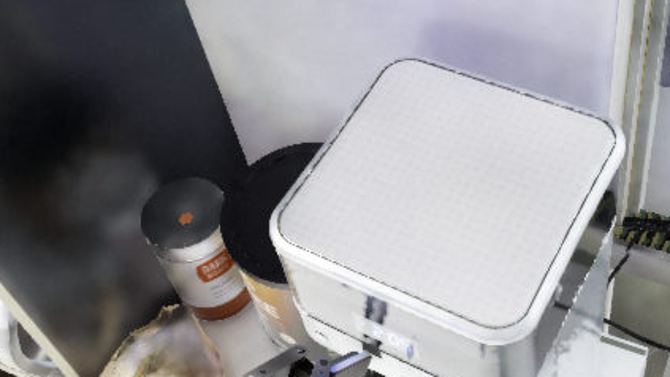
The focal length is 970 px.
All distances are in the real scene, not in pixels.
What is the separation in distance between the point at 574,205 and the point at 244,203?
0.388m

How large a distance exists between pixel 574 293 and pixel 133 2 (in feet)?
1.554

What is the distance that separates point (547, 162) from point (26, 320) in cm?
50.3

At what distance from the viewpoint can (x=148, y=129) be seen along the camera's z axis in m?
0.965

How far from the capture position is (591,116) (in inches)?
27.17

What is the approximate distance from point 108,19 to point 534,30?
373mm

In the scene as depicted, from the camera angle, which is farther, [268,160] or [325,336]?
[268,160]

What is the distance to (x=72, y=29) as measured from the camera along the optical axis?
32.50 inches

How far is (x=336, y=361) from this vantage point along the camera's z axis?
2.310 feet

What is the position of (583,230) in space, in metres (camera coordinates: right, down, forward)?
(0.166, 0.028, 0.642)

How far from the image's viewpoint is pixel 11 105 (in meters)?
0.787

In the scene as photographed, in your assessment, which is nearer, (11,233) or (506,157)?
(506,157)

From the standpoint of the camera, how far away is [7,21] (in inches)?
29.79

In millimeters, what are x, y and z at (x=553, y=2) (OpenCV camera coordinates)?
(169, -144, 743)

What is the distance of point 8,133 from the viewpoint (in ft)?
2.600

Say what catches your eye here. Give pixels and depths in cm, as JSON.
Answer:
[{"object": "crumpled bag", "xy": [184, 373], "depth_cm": 96.7}]

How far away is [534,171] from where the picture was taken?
66.8 cm

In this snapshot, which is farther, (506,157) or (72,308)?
(72,308)
